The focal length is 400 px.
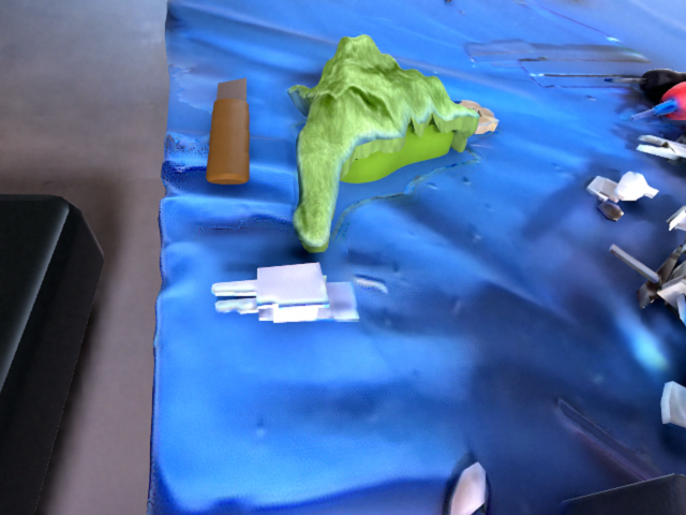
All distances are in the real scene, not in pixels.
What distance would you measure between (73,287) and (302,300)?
64.4cm

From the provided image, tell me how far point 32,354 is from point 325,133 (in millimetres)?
556

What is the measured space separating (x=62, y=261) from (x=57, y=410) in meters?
0.213

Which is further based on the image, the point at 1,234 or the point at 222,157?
the point at 1,234

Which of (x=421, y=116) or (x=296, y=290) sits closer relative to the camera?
(x=296, y=290)

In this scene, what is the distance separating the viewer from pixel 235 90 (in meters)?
0.224

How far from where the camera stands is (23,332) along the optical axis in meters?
0.522

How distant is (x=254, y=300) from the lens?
146mm

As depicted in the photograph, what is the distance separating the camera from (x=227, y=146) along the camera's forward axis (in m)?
0.190

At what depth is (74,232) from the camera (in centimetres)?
64.8

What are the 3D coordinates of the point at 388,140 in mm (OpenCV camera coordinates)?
(20, -52, 176)

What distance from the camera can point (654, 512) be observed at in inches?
3.36

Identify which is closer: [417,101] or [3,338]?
[417,101]

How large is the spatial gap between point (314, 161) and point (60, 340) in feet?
1.981

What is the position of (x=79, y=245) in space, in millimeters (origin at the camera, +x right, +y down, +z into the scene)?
(-423, -20, 660)

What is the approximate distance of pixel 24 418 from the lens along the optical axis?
0.502 m

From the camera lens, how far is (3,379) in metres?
0.484
